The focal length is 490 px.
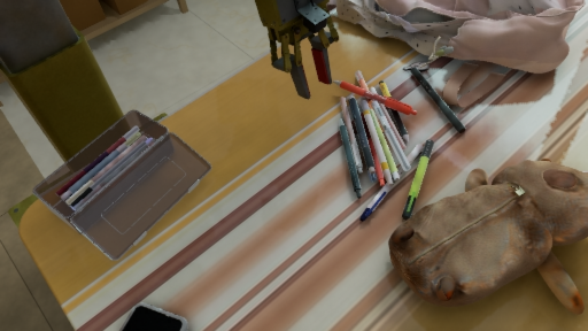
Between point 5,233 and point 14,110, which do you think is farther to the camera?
point 14,110

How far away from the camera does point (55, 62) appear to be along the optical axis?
844 millimetres

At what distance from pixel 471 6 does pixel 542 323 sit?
0.520 metres

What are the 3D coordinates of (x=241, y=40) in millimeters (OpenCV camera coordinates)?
(-228, -543, 2157)

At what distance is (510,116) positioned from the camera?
0.733m

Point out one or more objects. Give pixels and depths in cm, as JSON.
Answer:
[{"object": "translucent pencil box", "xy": [175, 170], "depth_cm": 69.7}, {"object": "pale pink pen", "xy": [342, 101], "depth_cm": 77.3}, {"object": "brown plush animal", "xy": [436, 240], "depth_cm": 55.7}, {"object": "red click pen", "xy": [409, 109], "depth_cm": 73.2}, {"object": "keychain charm", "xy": [440, 52], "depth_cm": 77.1}]

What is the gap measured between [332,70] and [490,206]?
0.374 metres

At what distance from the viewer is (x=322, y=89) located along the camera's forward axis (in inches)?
31.86

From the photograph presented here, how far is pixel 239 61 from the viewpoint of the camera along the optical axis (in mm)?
2068

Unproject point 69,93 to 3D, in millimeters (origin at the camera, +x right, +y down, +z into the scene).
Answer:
(-405, -130, 893)

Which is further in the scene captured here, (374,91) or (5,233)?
(5,233)

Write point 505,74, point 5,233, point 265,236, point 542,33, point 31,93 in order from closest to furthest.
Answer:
point 265,236, point 542,33, point 505,74, point 31,93, point 5,233

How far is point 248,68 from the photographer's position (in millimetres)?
860

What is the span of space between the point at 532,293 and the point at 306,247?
0.267 metres

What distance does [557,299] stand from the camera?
0.555 metres

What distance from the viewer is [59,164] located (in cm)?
178.9

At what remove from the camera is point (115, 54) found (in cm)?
217.9

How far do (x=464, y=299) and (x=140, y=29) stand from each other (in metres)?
2.124
